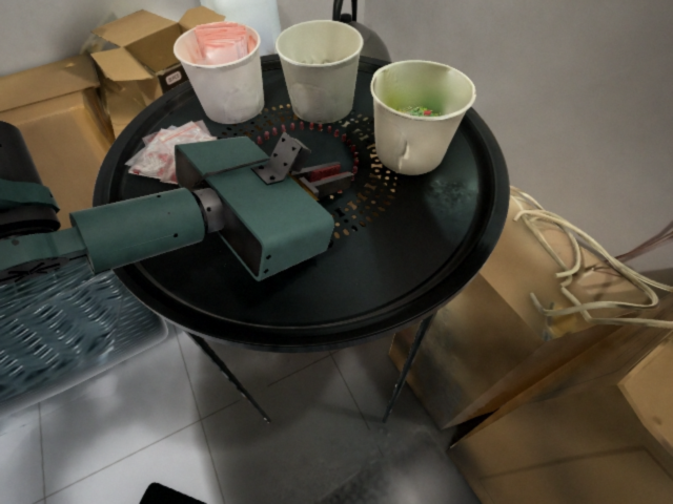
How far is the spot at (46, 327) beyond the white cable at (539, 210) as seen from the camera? Approx. 20.7 centimeters.
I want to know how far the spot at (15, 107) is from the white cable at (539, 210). Approx. 90.3 centimeters.
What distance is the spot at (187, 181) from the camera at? Approx. 35.8 centimeters.
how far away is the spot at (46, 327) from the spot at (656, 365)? Approx. 103.0 centimeters.
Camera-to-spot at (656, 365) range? Approx. 37.2 centimeters.
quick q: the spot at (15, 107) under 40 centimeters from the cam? No.
